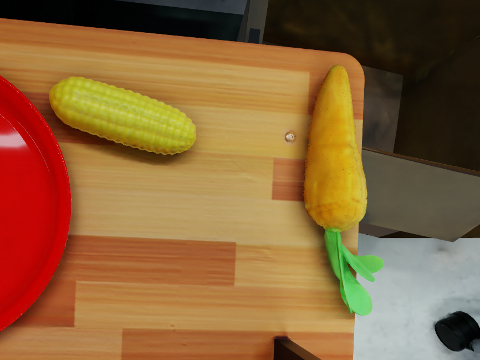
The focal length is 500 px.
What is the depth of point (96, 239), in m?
0.33
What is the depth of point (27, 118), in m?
0.31
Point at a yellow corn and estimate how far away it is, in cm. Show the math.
Pixel: (73, 95)
Endpoints: (49, 91), (195, 140)
Size in pixels = sqrt((195 - 49)^2 + (140 - 91)^2) = 154 px
Physical size: about 9.2 cm
Depth = focal length * physical size / size in pixels = 500 * 9.2 / 154 = 29.9 cm
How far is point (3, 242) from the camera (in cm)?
31.7
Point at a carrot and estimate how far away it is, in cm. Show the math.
Pixel: (323, 193)
Endpoints: (303, 198), (366, 187)
Size in pixels = sqrt((366 - 303)^2 + (198 - 187)^2) = 64 px
Physical size: about 3.9 cm
Depth = focal length * physical size / size in pixels = 500 * 3.9 / 64 = 30.5 cm
